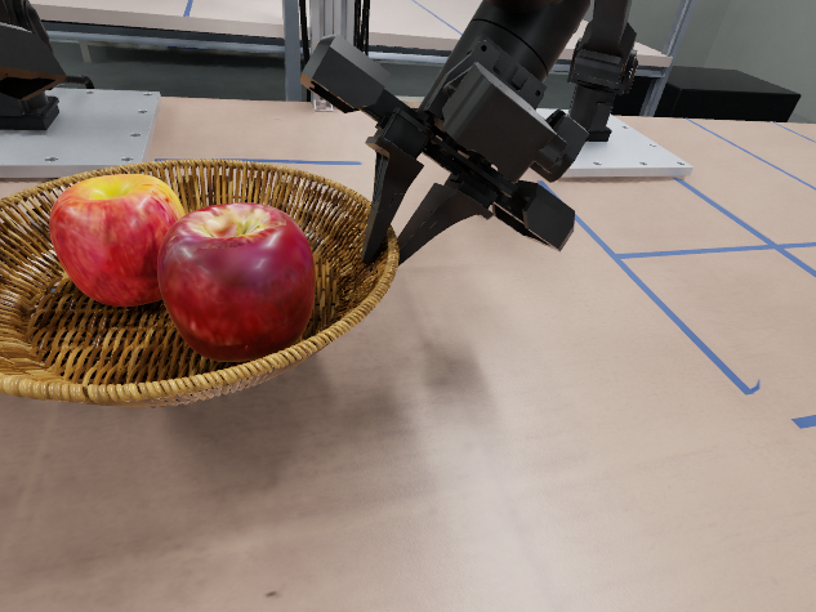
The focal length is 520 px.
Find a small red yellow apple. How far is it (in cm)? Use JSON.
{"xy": [85, 232], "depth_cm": 26.4}
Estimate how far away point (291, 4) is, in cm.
124.6
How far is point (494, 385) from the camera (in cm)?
38.6
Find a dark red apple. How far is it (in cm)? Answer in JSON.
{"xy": [236, 266], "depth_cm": 23.4}
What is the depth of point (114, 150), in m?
0.570
